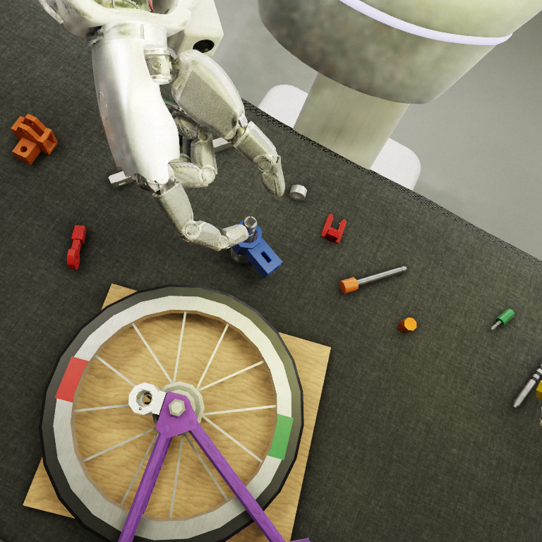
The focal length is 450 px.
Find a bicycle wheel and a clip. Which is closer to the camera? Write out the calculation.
Bicycle wheel: at (139, 428), depth ≈ 51.2 cm
Clip: at (331, 234), depth ≈ 61.5 cm
Depths: 51.2 < 61.5
Closer: bicycle wheel
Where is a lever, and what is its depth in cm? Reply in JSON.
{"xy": [77, 233], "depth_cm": 56.4}
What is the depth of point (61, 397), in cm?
46.6
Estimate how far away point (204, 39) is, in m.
0.367
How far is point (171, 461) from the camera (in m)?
0.506
